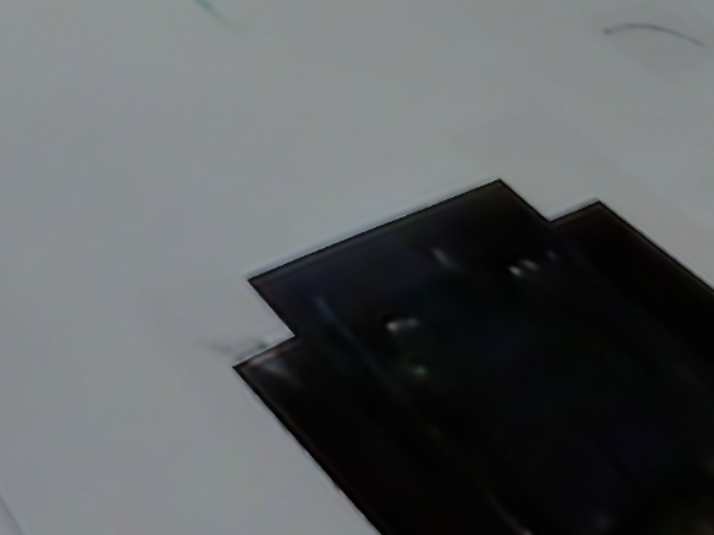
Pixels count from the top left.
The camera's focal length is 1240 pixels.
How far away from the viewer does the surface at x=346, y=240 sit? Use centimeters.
Approx. 37.1 centimeters
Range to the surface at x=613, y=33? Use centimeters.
Approx. 49.0 centimeters
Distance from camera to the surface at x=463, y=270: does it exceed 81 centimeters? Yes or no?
No
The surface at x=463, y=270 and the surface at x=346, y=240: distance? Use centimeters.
Approx. 3.6 centimeters
